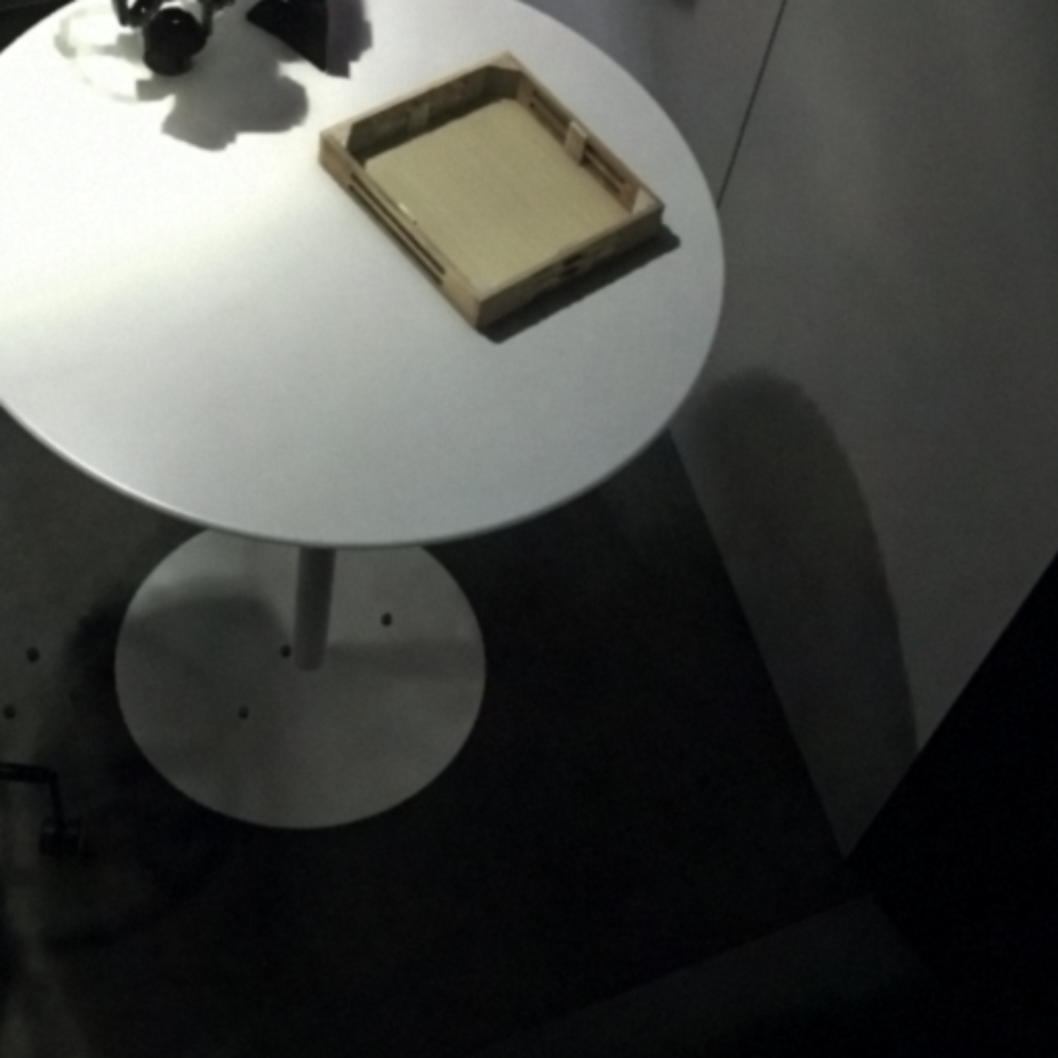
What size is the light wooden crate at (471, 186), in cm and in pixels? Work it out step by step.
True size ≈ 30.9 cm
Edge pixels: (406, 92), (577, 276)
Apparent size = sqrt((577 - 406)^2 + (276 - 92)^2) = 251 px
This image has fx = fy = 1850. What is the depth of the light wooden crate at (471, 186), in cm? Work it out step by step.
Depth = focal length * true size / apparent size = 1850 * 30.9 / 251 = 227.7 cm
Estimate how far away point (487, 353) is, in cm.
209.1
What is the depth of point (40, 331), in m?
1.984
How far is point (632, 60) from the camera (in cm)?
329.6
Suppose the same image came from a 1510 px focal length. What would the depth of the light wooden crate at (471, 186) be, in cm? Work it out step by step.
Depth = focal length * true size / apparent size = 1510 * 30.9 / 251 = 185.9 cm
